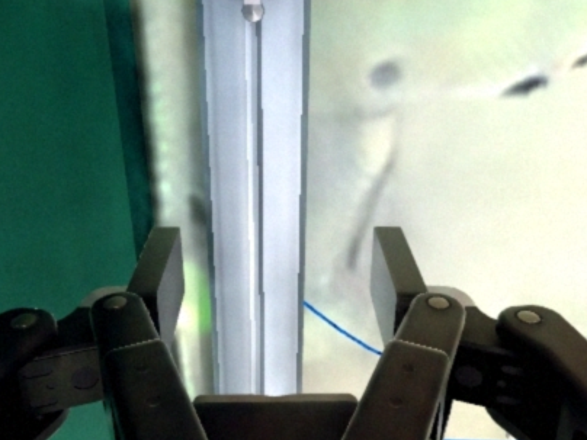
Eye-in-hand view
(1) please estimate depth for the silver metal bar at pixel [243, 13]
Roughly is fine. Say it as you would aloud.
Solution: fifteen centimetres
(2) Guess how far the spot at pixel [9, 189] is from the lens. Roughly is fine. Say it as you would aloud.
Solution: twenty-one centimetres
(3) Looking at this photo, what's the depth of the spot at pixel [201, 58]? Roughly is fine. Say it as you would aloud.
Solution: fifteen centimetres
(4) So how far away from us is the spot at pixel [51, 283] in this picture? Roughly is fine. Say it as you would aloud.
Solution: twenty-three centimetres
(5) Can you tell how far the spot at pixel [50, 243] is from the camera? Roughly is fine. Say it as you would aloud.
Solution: twenty-two centimetres
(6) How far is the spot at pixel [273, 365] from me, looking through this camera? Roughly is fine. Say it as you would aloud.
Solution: nineteen centimetres
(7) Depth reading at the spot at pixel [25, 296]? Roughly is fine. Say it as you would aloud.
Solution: twenty-three centimetres
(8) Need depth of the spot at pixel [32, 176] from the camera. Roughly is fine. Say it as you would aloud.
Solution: twenty-one centimetres
